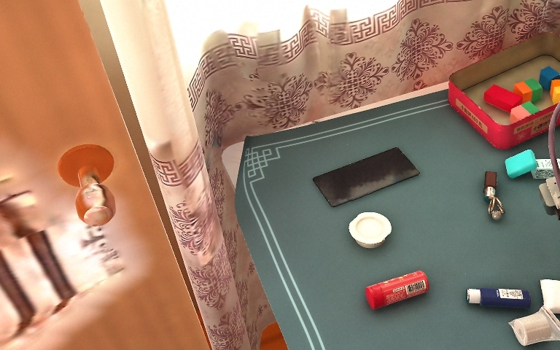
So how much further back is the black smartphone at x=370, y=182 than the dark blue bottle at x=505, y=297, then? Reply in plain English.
I'd say 0.22 m.
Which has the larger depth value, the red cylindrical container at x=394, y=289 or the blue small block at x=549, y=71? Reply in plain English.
The blue small block, I'd say.
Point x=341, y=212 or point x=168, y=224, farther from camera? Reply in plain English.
Point x=168, y=224 sits farther back.
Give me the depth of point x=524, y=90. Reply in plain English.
About 1.28 m.
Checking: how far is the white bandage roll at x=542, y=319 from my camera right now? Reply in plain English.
About 0.94 m.
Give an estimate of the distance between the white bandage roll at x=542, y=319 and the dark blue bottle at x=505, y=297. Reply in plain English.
Straight line: 0.06 m.
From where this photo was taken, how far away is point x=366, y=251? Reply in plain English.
That's 1.09 m.
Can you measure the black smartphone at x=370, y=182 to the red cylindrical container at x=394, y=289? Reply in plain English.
Just about 0.25 m.
